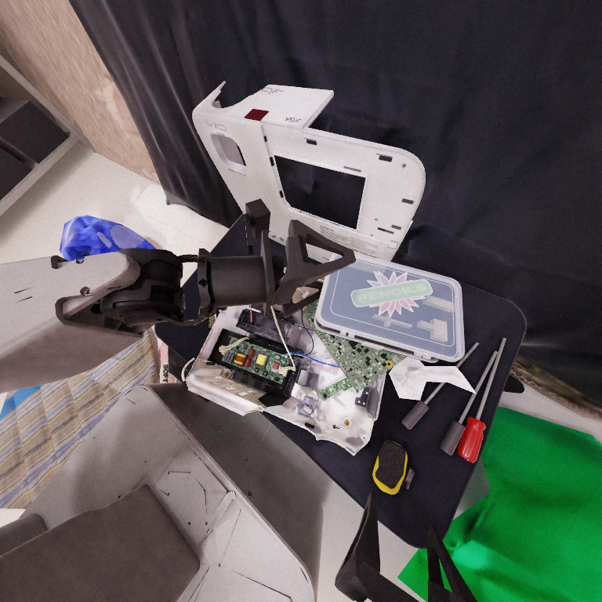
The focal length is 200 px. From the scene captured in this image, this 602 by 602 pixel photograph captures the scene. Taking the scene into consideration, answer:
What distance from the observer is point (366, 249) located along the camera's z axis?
29.7cm

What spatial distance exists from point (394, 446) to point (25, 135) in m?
2.156

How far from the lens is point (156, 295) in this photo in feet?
0.605

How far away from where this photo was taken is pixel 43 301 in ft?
0.496

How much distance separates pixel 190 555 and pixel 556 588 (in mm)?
563

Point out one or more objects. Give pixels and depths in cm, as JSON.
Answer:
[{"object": "clear plastic box", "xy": [401, 297], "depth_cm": 23.5}, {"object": "red handled screwdriver", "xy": [474, 431], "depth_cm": 27.8}, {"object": "white tissue paper", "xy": [412, 387], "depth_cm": 32.1}, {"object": "grey handled screwdriver", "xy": [455, 432], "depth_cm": 28.4}, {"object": "white projector top cover", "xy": [273, 122], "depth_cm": 20.8}]

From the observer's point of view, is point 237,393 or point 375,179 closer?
point 375,179

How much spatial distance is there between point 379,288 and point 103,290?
0.269 metres

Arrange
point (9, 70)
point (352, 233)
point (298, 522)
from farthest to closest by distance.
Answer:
point (9, 70) → point (298, 522) → point (352, 233)

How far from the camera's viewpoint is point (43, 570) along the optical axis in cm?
21.6

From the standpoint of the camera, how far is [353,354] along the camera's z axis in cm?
28.8

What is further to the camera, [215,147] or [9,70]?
[9,70]

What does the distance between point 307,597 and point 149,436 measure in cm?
36.2

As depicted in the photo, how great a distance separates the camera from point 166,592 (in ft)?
0.846

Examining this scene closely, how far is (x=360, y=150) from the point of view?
18.4 cm

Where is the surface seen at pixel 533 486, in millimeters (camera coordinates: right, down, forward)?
(454, 362, 381)

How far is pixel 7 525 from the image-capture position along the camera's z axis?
33.9 cm

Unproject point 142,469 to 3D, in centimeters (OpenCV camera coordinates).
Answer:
(-30.0, 31.7, 36.8)
